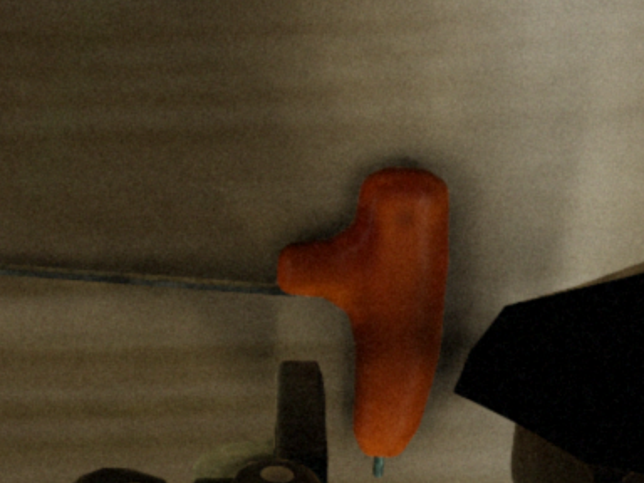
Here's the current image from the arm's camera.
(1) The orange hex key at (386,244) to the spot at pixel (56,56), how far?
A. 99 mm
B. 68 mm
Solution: B
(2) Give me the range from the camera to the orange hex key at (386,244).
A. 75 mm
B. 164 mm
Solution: B
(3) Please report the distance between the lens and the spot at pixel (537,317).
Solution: 18 mm.
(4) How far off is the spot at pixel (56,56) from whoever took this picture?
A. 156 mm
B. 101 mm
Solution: A
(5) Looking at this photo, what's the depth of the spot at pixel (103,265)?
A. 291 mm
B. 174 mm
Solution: B
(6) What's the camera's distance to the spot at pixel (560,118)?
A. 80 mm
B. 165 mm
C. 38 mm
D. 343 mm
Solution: B
